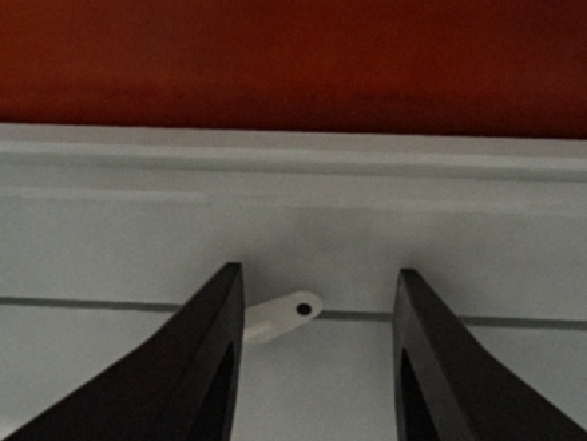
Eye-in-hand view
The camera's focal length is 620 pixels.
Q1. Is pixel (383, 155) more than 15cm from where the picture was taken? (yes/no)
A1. no

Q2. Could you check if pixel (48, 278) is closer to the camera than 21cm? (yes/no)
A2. yes

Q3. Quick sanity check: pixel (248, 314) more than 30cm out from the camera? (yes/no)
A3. no

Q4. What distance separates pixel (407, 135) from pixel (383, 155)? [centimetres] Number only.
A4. 0.8

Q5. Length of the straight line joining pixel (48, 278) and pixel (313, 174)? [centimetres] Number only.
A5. 5.7

